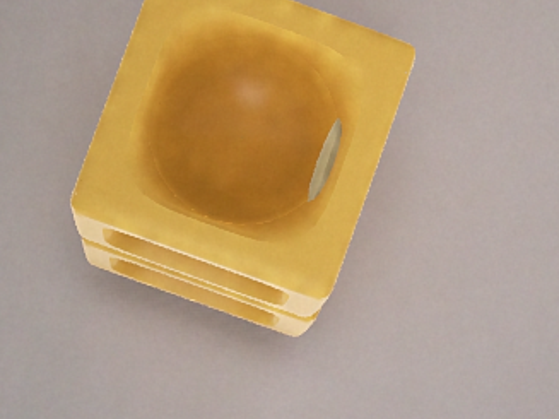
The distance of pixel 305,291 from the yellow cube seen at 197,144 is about 3.2 cm.
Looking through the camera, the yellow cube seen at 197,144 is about 44.9 cm away.
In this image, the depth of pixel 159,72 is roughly 43.9 cm.
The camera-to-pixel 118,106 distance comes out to 43.6 cm.
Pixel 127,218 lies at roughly 43.4 cm from the camera.
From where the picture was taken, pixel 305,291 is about 43.5 cm away.
